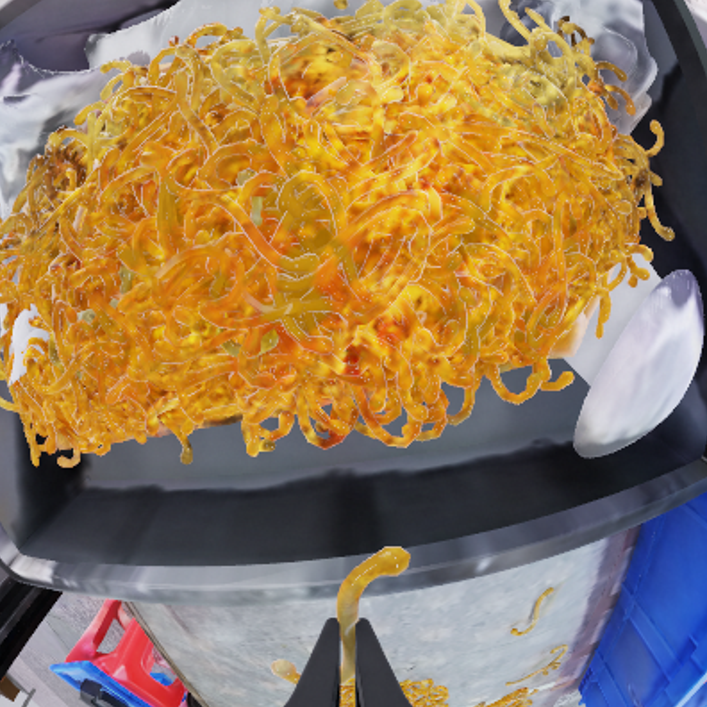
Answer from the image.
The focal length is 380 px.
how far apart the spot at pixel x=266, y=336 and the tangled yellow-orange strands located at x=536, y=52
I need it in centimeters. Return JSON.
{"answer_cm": 16}
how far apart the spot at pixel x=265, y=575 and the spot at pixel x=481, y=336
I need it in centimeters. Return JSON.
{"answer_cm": 13}
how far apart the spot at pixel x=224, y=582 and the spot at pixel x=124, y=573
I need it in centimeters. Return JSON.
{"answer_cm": 5}
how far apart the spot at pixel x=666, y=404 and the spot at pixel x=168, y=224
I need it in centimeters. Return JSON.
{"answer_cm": 23}
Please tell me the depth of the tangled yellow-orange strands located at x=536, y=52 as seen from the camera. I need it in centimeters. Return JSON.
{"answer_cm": 11}
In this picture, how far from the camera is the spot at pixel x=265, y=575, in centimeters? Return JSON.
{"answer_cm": 13}
